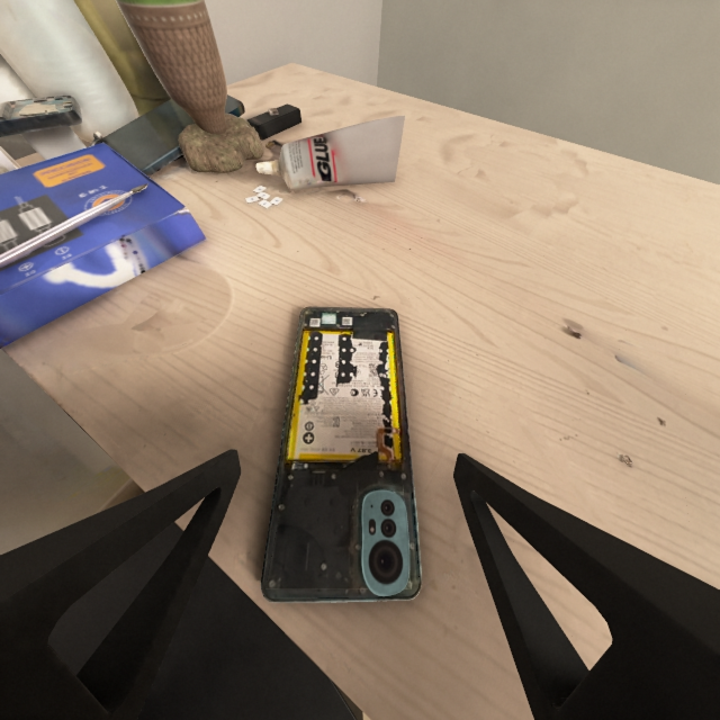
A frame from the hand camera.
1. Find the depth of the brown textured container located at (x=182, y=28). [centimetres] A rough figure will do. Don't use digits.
Eighteen centimetres.
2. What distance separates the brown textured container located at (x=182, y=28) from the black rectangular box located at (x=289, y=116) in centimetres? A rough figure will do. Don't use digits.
Fifteen centimetres.
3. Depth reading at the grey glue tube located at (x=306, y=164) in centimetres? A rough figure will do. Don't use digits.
Twenty-two centimetres.
